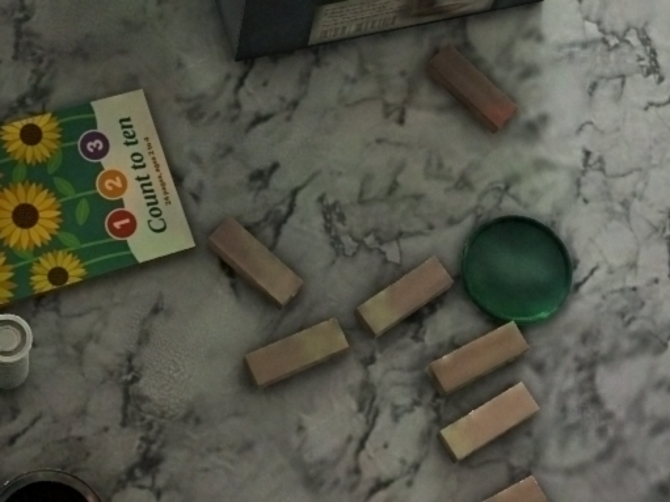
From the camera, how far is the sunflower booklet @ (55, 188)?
~143 cm.
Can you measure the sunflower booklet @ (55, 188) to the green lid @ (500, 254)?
~34 cm.
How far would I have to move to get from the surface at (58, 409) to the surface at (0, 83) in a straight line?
~26 cm.
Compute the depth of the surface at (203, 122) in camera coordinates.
~147 cm.
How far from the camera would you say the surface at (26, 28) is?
~148 cm.
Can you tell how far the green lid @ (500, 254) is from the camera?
~147 cm.
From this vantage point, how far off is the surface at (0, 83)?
~146 cm.
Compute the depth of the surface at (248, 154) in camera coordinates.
~147 cm.
